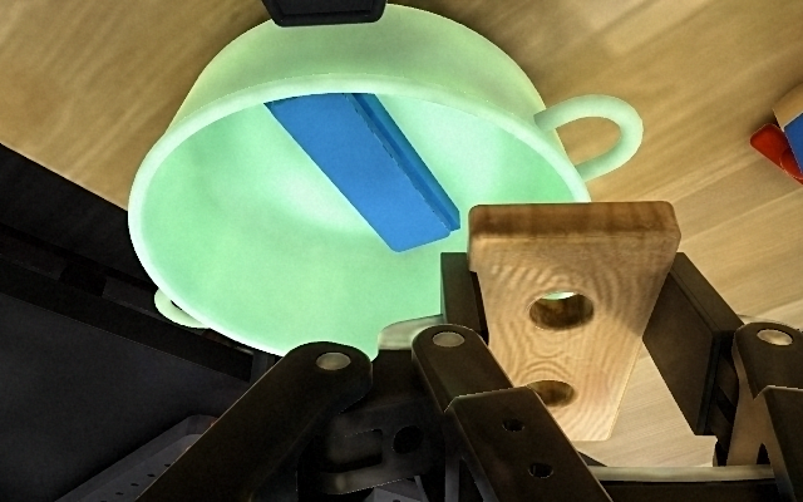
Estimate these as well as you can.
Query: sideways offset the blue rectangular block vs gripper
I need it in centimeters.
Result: left 5.2
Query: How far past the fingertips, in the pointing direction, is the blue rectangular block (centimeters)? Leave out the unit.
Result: 10.9
